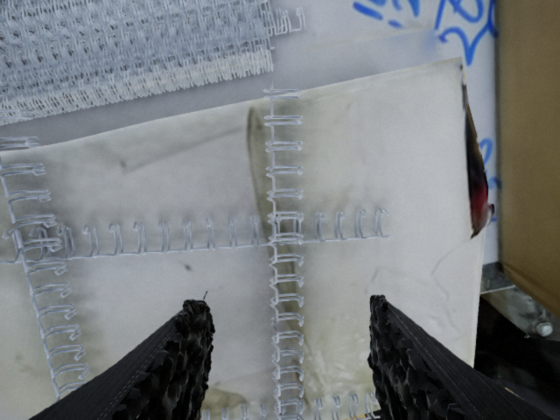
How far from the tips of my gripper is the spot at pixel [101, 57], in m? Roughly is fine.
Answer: 0.18 metres
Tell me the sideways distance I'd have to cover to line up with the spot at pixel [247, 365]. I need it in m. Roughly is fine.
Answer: left by 0.02 metres
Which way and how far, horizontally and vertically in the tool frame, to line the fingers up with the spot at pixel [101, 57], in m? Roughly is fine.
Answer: left by 0.10 metres and up by 0.05 metres
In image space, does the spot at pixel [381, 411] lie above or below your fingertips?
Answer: below
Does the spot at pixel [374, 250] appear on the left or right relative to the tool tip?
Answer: right
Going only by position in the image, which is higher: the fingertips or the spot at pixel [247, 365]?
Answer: the fingertips
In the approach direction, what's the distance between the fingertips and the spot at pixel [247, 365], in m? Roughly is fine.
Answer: 0.04 metres
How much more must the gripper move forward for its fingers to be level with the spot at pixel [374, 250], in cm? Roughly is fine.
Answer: 5 centimetres
